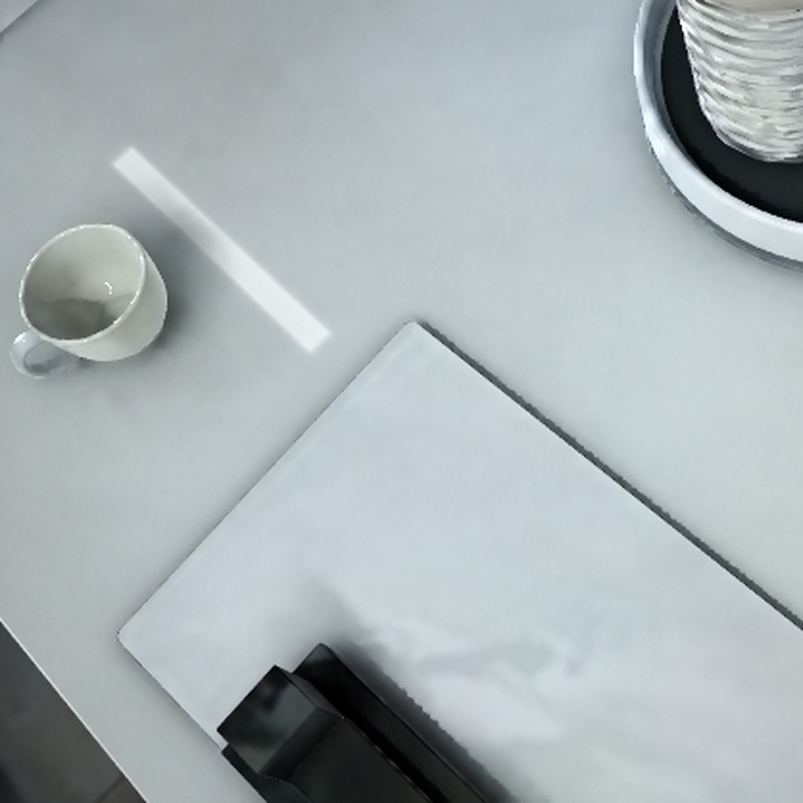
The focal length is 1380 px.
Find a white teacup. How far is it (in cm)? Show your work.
Pixel: (106, 267)
Opposite edges: (21, 311), (161, 277)
Size in the image = sqrt((161 - 21)^2 + (311 - 277)^2) = 144 px
Real size: about 6.5 cm
Distance = focal length * real size / size in the image = 1380 * 6.5 / 144 = 62.3 cm
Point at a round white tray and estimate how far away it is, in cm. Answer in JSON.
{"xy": [750, 210], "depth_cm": 61.6}
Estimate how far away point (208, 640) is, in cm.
61.3
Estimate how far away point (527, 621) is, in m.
0.592
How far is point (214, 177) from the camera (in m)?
0.721
